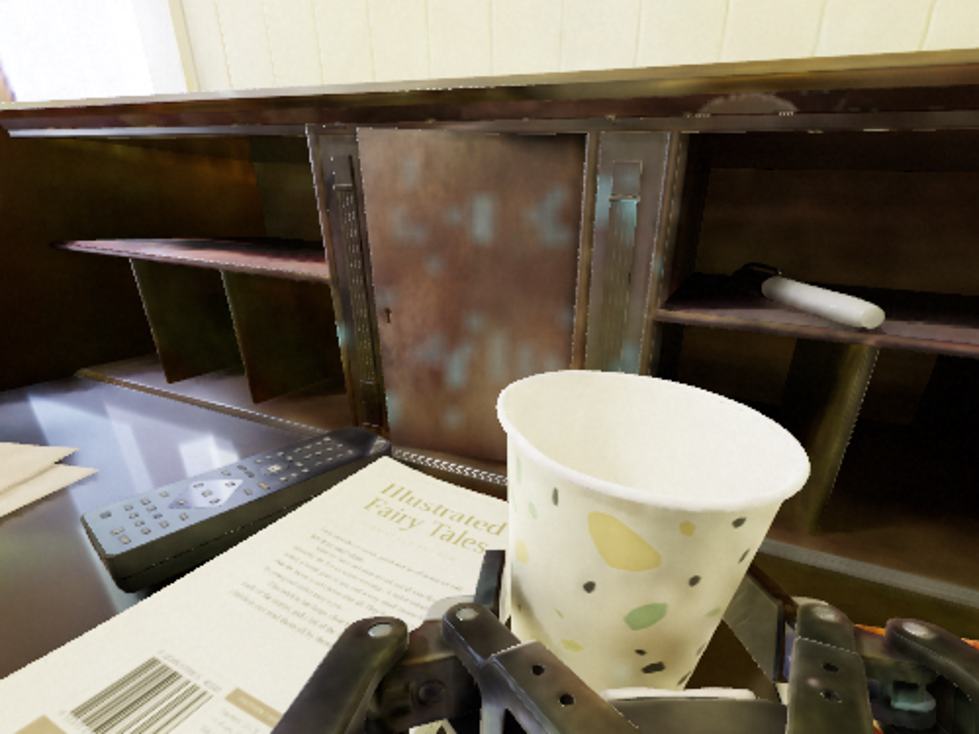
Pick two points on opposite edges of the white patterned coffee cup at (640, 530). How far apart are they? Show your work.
Physical size ≈ 6.9 cm
Opposite edges: (507, 452), (738, 588)
Apparent size = √((738 − 507)² + (588 − 452)²) = 268 px
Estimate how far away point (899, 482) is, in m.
0.356
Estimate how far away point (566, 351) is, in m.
0.315
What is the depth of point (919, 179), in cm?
39.4
